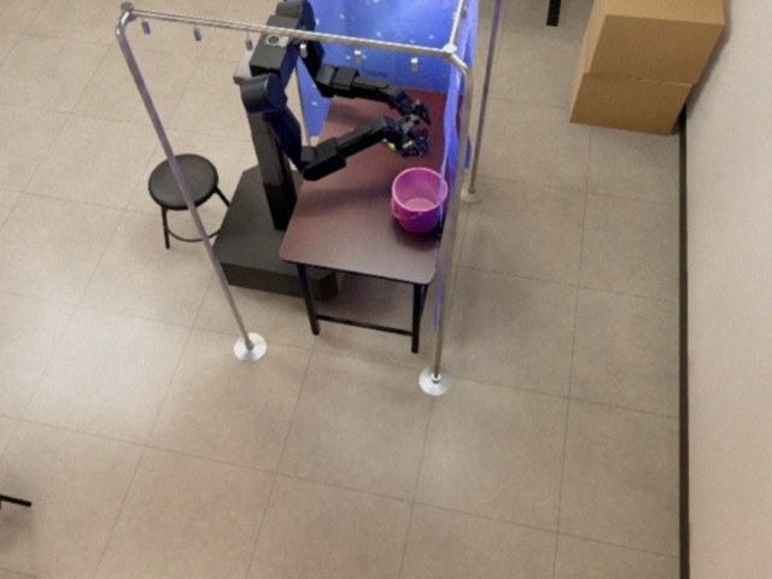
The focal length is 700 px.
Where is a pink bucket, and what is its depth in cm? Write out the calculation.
Location: (417, 203)
Endpoints: (415, 167), (415, 232)
Apparent size = 232 - 167 = 65 px
Real size: about 24.7 cm
Distance = focal length * real size / apparent size = 700 * 24.7 / 65 = 266.0 cm
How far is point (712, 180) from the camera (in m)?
3.265
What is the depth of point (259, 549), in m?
2.849
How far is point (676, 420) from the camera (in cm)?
310.0
